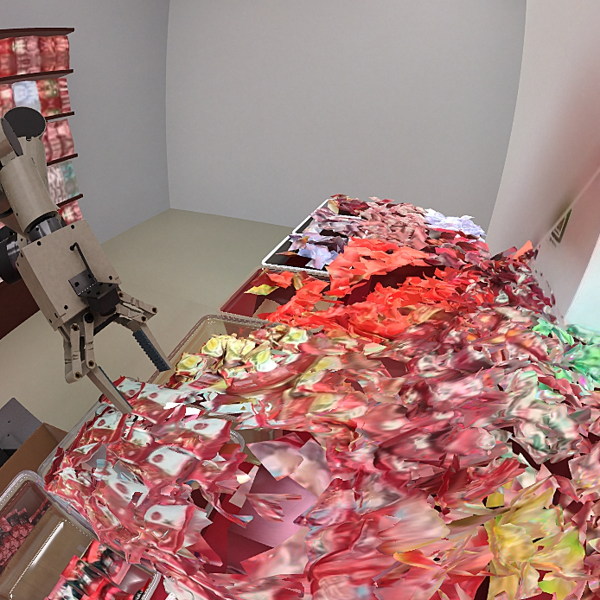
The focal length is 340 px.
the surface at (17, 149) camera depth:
10 inches
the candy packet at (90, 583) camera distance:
10 inches
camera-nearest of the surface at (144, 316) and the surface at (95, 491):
The surface at (95, 491)
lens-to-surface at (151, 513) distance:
9 inches
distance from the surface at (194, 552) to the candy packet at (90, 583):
9 inches
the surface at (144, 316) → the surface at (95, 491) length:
7 inches
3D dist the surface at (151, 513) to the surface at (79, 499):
4 inches
